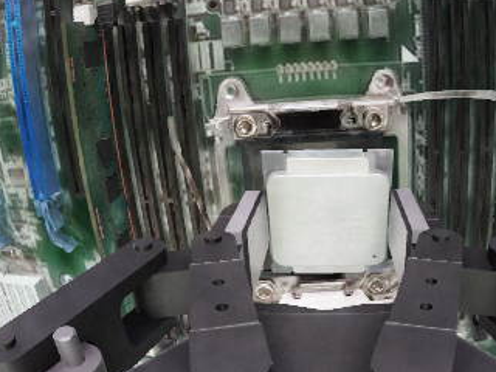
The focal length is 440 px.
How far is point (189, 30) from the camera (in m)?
0.156
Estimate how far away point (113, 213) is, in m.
0.153
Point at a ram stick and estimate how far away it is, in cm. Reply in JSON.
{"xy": [96, 96], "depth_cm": 14.6}
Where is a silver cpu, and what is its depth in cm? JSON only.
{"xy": [334, 192], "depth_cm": 14.8}
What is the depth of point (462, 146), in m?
0.164
